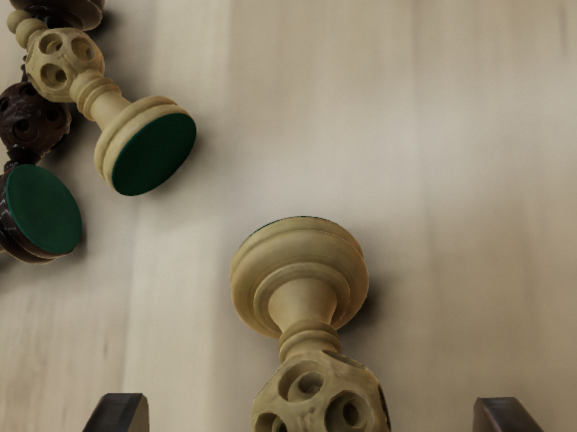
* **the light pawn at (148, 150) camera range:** 0.191 metres
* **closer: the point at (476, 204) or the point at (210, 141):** the point at (476, 204)
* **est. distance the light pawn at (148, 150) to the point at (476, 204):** 0.083 metres
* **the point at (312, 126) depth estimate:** 0.195 metres
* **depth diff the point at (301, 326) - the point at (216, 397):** -0.036 metres
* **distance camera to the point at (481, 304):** 0.165 metres
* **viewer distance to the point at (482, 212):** 0.171 metres
